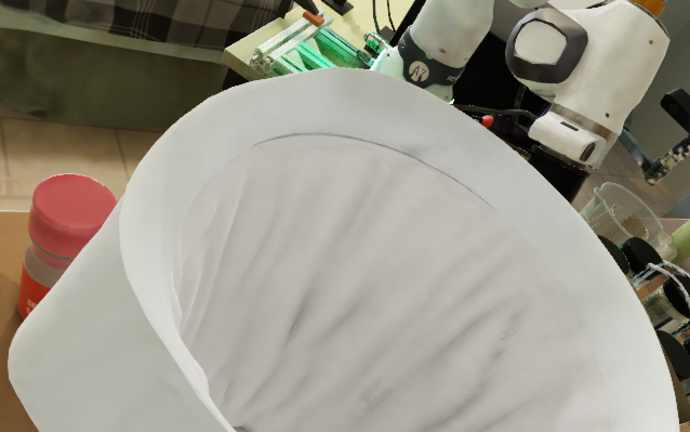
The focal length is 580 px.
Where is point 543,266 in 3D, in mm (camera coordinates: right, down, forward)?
(110, 28, 315)

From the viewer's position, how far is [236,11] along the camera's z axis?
1.663 m

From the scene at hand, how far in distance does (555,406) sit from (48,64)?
1706 millimetres

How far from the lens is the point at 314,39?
3.805 ft

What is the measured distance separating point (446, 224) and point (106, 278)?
8.38 inches

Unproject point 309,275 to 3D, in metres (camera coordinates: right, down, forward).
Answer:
(-0.022, 0.038, 0.369)

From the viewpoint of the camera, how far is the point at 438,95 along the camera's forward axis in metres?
1.014

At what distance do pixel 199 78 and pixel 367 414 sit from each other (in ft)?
5.328

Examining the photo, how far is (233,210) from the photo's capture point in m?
0.277

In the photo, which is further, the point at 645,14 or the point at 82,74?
the point at 82,74

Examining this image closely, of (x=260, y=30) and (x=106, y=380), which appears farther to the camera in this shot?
(x=260, y=30)

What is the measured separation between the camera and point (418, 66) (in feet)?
3.198

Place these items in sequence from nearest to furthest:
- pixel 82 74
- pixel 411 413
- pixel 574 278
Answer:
pixel 574 278
pixel 411 413
pixel 82 74

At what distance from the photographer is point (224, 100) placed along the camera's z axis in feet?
0.778

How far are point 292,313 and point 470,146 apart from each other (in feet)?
0.526

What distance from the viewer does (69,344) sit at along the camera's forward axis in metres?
0.181

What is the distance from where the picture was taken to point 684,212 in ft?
6.416
